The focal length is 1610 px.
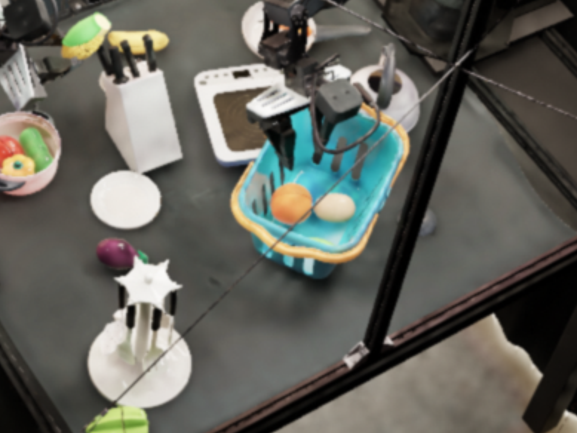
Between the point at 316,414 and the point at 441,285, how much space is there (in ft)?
2.583

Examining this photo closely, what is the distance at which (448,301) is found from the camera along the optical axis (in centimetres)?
227.6

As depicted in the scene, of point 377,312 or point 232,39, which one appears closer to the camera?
point 377,312

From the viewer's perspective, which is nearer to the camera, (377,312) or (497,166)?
(377,312)

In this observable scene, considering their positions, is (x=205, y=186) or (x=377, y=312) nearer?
(x=377, y=312)

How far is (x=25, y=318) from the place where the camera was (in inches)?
85.89

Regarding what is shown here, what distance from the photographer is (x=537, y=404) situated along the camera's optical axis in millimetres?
2980

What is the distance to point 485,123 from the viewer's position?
2.469m

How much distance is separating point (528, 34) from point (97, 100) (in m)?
0.691

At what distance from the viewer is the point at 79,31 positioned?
205.9 cm

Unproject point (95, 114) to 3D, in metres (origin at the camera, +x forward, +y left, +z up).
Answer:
(2.393, 0.287, 0.151)

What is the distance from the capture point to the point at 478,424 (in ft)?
9.970

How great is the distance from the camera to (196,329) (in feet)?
7.225

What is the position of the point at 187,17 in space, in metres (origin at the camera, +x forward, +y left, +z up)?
(2.525, 0.158, 0.313)

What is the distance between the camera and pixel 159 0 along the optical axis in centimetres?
253.8

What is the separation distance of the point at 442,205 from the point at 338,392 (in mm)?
354

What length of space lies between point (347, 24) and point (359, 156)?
0.859 feet
